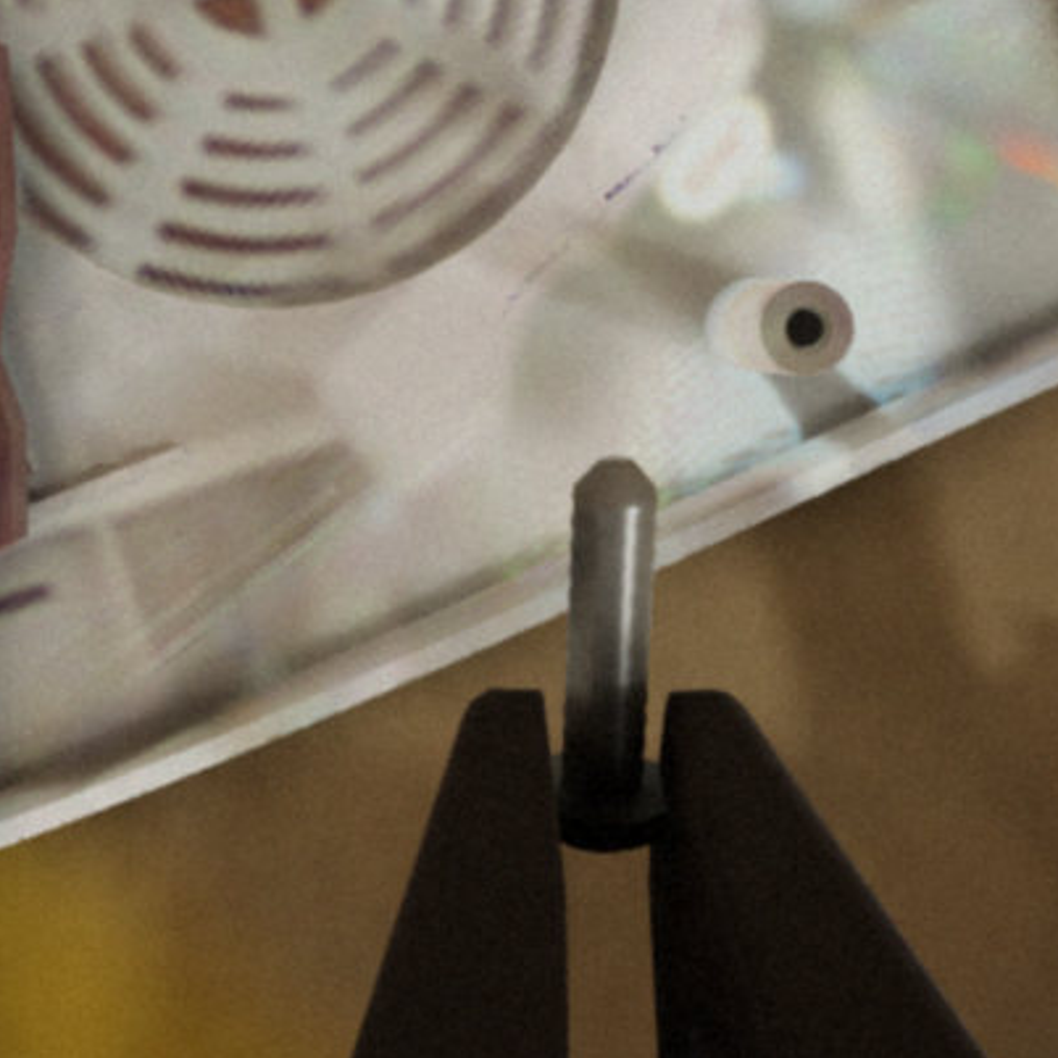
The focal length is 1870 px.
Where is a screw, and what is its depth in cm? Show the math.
Location: (611, 764)
Edge pixels: (598, 460), (611, 852)
Size in pixels = √((611 − 598)² + (852 − 460)²) = 392 px
Physical size ≈ 1.8 cm
Depth = focal length × physical size ÷ size in pixels = 1870 × 1.8 ÷ 392 = 8.6 cm
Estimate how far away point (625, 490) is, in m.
0.08
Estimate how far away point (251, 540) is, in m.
0.20
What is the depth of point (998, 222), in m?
0.20
